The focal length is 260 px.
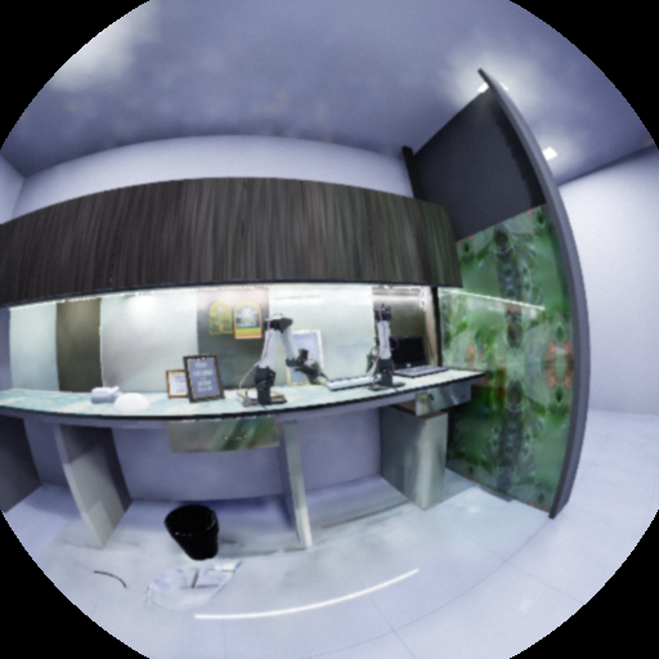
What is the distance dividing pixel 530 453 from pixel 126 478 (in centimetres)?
261.6

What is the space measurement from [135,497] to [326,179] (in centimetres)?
286.4

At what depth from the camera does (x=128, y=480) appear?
4.013ft

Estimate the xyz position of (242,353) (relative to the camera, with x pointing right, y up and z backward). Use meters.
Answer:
(-0.529, -0.145, -1.511)

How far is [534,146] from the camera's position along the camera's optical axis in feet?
2.86

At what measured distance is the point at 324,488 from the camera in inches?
64.55

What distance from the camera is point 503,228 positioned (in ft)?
4.03

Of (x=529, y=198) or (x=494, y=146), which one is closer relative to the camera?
(x=529, y=198)

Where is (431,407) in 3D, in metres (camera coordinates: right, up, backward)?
(0.537, -0.409, -1.246)

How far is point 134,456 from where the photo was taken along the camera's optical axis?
1.27 m

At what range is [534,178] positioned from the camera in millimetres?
995

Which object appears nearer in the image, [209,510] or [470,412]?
[209,510]

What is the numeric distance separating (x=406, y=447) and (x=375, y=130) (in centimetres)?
243.7

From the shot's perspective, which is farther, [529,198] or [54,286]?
[529,198]

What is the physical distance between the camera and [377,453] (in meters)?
1.82

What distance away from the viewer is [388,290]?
1.85 metres

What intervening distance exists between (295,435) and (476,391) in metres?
1.21

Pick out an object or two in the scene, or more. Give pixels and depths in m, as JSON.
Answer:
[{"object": "drawer", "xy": [224, 429], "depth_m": 0.933}]
